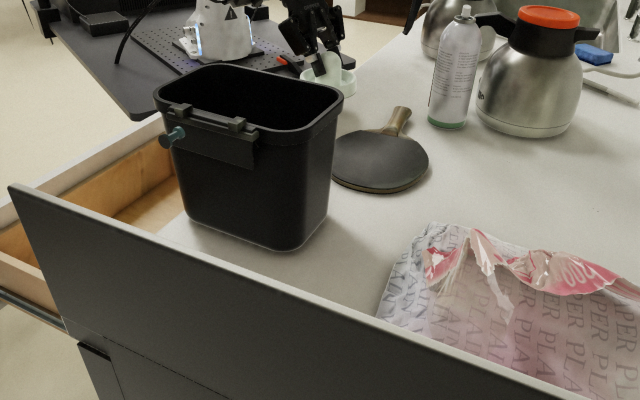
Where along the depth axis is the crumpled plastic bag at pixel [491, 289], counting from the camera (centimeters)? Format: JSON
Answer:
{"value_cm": 37.6}
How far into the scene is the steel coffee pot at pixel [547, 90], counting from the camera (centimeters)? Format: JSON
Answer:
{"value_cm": 76.4}
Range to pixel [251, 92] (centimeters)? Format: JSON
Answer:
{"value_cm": 60.1}
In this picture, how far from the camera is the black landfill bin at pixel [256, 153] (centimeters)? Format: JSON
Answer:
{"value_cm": 49.0}
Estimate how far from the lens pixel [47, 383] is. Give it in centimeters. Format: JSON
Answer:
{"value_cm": 138.8}
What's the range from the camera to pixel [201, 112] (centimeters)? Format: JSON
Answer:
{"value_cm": 49.1}
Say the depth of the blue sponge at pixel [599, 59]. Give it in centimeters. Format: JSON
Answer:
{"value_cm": 110.1}
